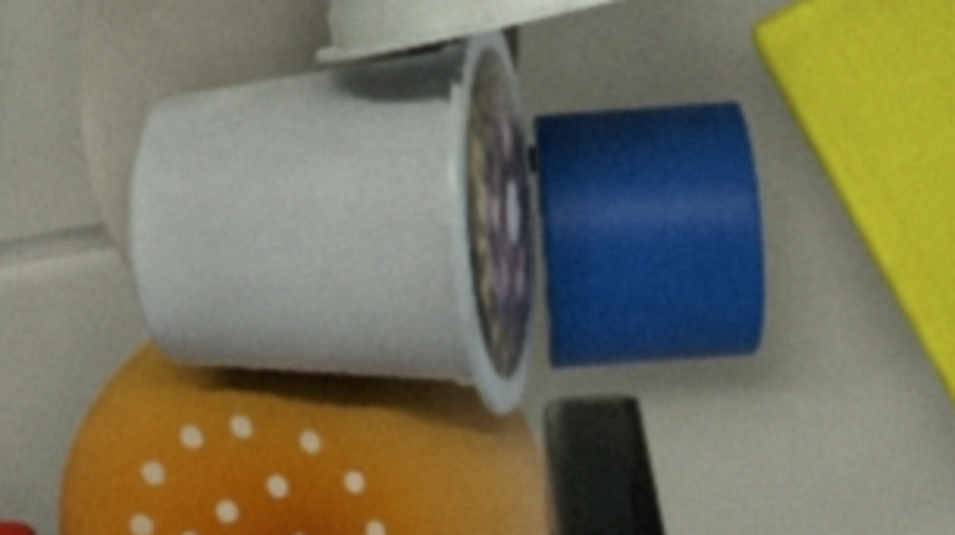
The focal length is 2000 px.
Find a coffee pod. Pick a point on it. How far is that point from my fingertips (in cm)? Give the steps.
Where the fingertips would meet: pixel (849, 499), depth ≈ 16.5 cm
Coffee pod: pixel (327, 267), depth ≈ 23.8 cm
Ahead = object depth - fingertip depth = 23.8 - 16.5 = 7.3 cm
Right of the fingertips ≈ -4.9 cm
Down from the fingertips ≈ -1.0 cm
Distance = √(ahead² + right² + down²) = √(7.3² + (-4.9)² + (-1.0)²) = 8.8 cm
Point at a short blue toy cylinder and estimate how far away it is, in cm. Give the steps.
Location: (643, 248)
Edge pixels: (642, 106), (660, 362)
Span in the image = √((660 - 642)² + (362 - 106)²) = 257 px
True span ≈ 3.5 cm
Distance from the camera = focal length · true span / span in the image = 2000 · 3.5 / 257 = 27.2 cm
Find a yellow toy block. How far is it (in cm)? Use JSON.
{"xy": [925, 136], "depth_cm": 26.9}
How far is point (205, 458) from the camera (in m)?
0.27
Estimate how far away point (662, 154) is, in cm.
26.9
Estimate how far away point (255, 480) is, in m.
0.27
